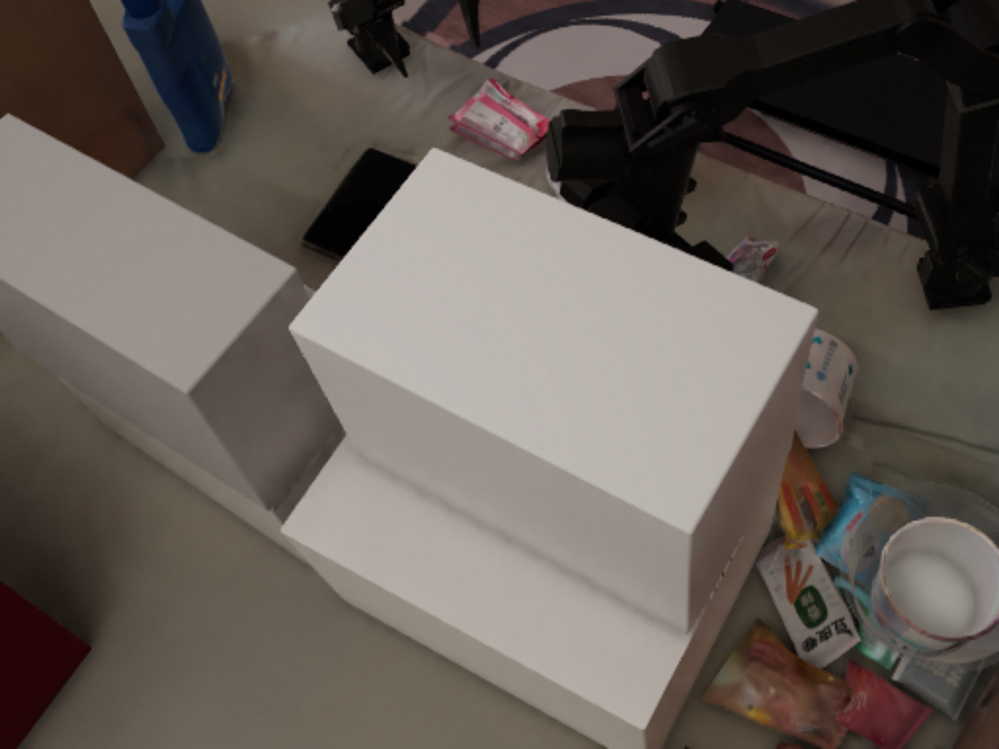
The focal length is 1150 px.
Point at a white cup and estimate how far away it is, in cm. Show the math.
Location: (943, 576)
Opposite edges: (934, 517), (934, 650)
Apparent span = 650 − 517 = 133 px
True span ≈ 12.0 cm
Depth = focal length × true span ÷ apparent span = 1150 × 12.0 ÷ 133 = 103.8 cm
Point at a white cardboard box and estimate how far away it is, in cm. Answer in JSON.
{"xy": [679, 377], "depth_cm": 76.8}
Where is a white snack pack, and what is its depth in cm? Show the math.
Location: (800, 605)
Opposite edges: (776, 539), (836, 659)
Apparent span = √((836 − 776)² + (659 − 539)²) = 134 px
True span ≈ 12.8 cm
Depth = focal length × true span ÷ apparent span = 1150 × 12.8 ÷ 134 = 109.9 cm
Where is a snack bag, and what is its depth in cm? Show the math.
Location: (810, 710)
Opposite edges: (728, 657), (844, 735)
Apparent span = √((844 − 728)² + (735 − 657)²) = 140 px
True span ≈ 12.2 cm
Depth = focal length × true span ÷ apparent span = 1150 × 12.2 ÷ 140 = 100.2 cm
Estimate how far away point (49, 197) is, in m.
0.951
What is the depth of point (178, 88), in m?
1.397
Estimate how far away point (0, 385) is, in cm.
135.8
